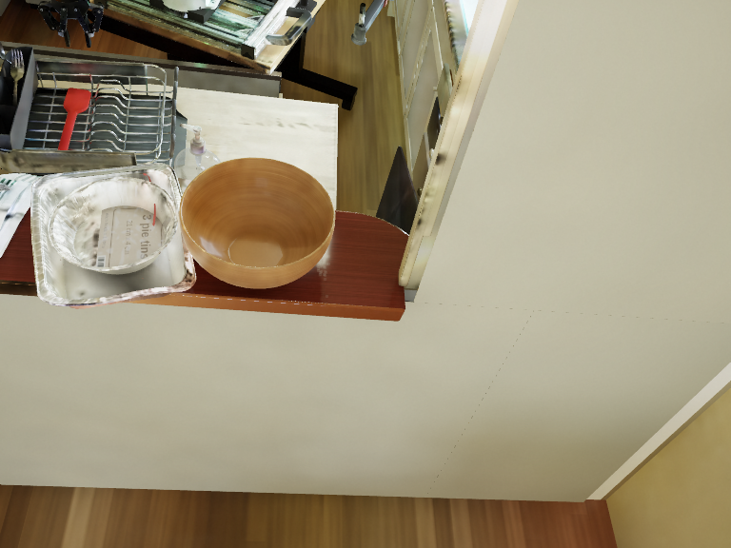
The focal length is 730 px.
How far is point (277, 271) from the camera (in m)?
1.239
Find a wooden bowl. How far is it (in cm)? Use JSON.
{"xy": [258, 216], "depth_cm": 144.3}
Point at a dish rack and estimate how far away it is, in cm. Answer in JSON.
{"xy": [129, 76], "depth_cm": 178.9}
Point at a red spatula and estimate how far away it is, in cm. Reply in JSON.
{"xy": [71, 101], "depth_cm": 174.1}
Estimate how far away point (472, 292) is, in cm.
143.3
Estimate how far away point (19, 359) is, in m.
1.580
